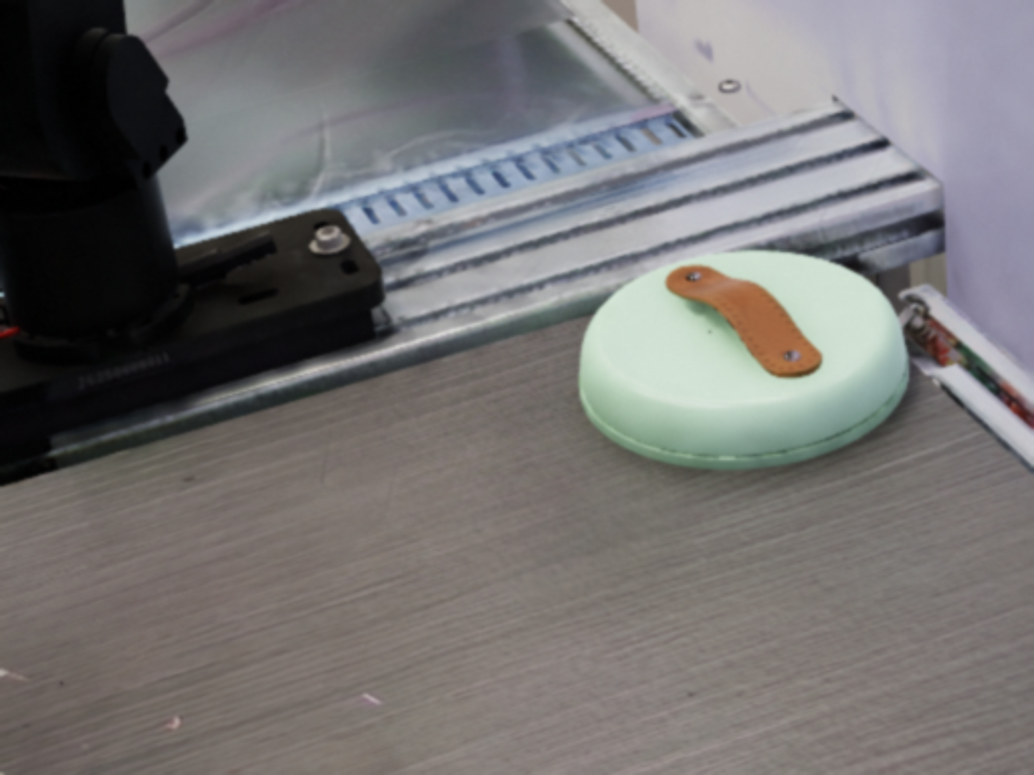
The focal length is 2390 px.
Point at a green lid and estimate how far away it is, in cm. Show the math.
Position in the image: (679, 386)
Edges: (580, 360), (908, 360)
Apparent size = 908 − 580 = 328 px
Physical size ≈ 10.9 cm
Distance from the camera = focal length × physical size ÷ apparent size = 2390 × 10.9 ÷ 328 = 79.4 cm
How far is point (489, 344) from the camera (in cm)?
88.1
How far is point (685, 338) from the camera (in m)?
0.81
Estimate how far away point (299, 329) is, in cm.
85.8
